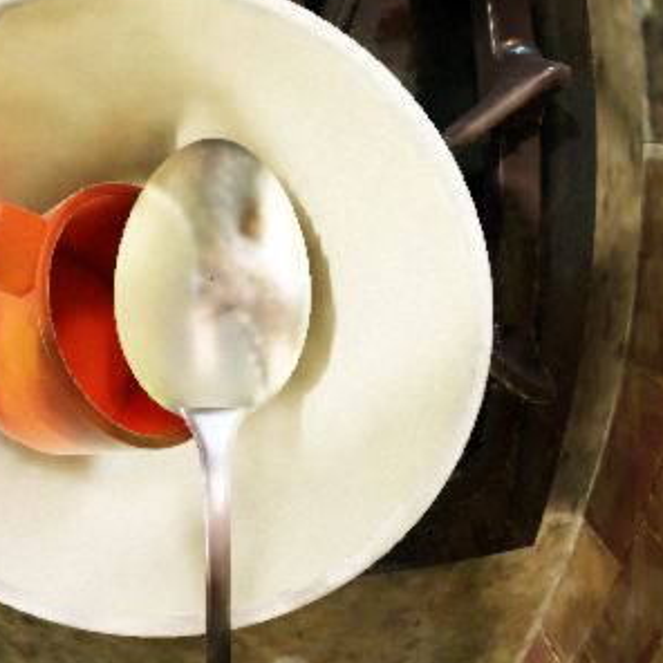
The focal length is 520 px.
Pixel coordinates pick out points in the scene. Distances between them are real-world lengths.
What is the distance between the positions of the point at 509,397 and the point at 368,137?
0.143m

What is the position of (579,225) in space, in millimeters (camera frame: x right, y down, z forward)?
(109, -47, 208)

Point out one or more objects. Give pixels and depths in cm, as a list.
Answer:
- metal spoon (234, 301): 10.7 cm
- red measuring cup (48, 359): 7.0 cm

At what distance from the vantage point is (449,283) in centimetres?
7.9

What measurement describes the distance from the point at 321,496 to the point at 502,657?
1.056ft

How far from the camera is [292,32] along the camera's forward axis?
0.194ft

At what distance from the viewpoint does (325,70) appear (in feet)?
0.213

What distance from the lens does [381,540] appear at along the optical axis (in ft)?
0.282

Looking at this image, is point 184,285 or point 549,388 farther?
point 549,388

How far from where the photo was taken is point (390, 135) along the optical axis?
0.229 ft

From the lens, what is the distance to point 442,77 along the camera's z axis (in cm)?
17.8

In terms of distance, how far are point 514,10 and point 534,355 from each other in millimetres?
120

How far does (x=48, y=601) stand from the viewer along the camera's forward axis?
0.081 meters

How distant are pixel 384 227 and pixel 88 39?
0.059 meters

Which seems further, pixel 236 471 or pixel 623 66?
pixel 623 66

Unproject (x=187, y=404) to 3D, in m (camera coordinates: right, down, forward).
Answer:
(-0.028, 0.014, 0.098)

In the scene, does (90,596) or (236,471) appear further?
(236,471)

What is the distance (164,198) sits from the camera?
9.9 centimetres
